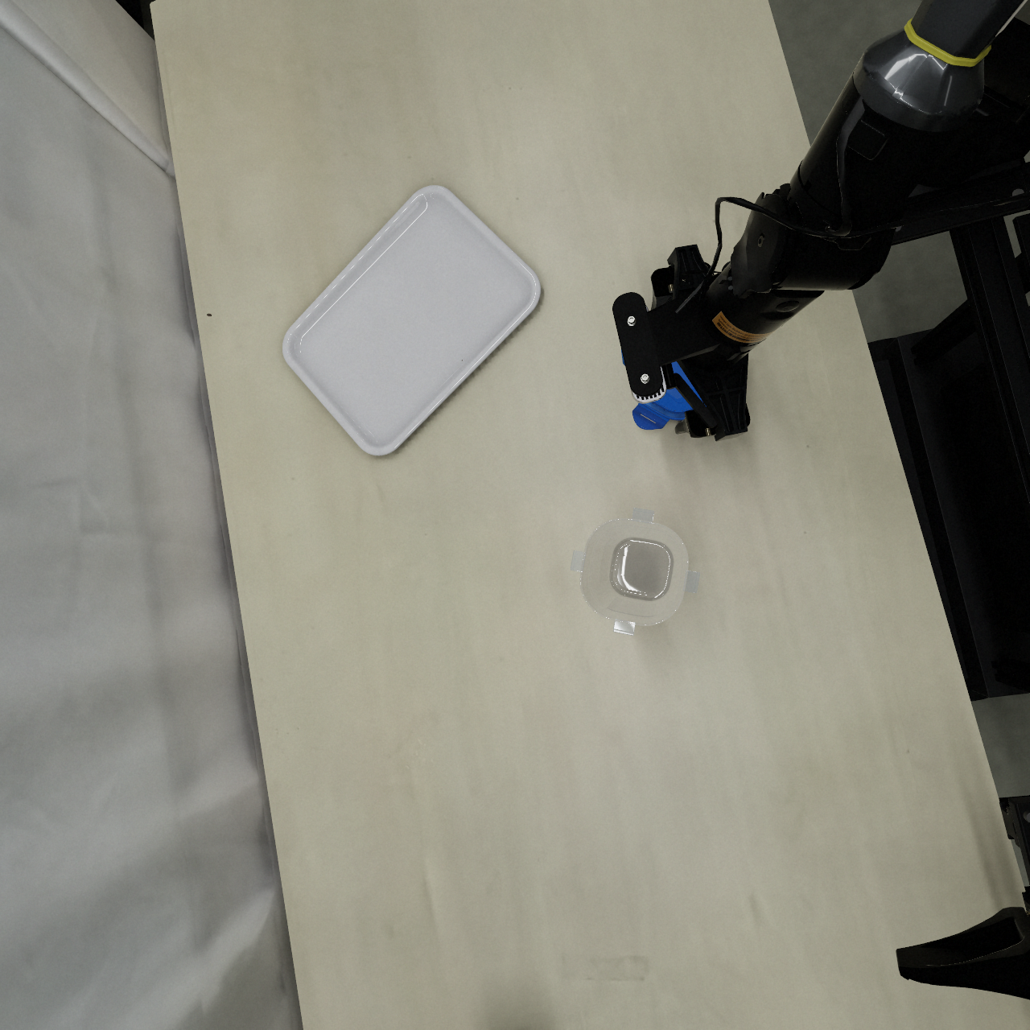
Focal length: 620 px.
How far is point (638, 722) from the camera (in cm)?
59.3
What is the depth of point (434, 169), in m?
0.686
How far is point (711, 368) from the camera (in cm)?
50.2
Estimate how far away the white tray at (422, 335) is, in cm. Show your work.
True size ~ 25.8 cm
Edge pixels: (323, 404), (493, 232)
Size in pixels = sqrt((493 - 323)**2 + (404 - 232)**2) = 242 px
Distance from the camera = focal length * true size / size in pixels = 620 * 25.8 / 242 = 66.1 cm
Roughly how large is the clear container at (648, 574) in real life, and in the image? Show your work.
True size ~ 8.2 cm
Edge pixels: (594, 529), (674, 613)
Size in pixels = sqrt((674 - 594)**2 + (613 - 529)**2) = 116 px
